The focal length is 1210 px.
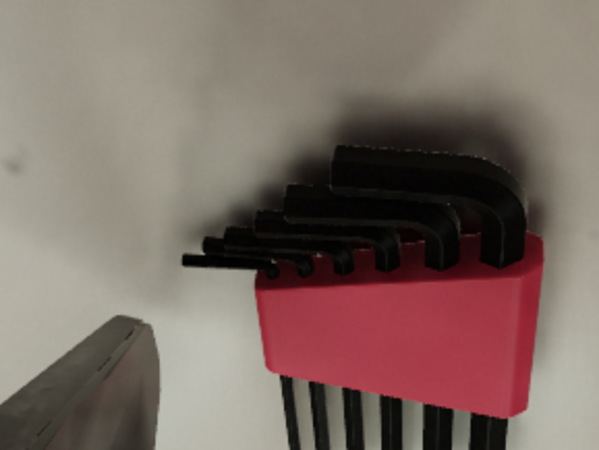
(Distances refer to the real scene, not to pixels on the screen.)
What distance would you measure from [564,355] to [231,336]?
0.045m

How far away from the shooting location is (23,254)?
6.03 inches

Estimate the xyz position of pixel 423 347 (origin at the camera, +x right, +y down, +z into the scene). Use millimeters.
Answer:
(15, 15, 149)

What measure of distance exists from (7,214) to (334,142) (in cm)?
4.1

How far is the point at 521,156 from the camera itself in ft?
0.450

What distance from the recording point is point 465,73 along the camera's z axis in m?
0.130

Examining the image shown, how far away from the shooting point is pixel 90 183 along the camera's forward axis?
5.69 inches

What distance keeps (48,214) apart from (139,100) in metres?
0.022

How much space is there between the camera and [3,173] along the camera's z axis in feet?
0.473

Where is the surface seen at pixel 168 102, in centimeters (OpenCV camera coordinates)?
(-1.4, -1.3, 13.6)

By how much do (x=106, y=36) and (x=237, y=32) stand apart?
0.045 feet

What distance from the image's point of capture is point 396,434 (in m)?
0.166

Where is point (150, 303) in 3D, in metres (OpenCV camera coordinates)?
(-0.019, 0.010, 0.158)

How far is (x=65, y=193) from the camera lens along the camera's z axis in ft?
0.478

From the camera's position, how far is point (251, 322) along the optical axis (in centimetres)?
15.9

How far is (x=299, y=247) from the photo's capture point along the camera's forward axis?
5.62 inches

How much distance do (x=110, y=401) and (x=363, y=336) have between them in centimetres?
3.7
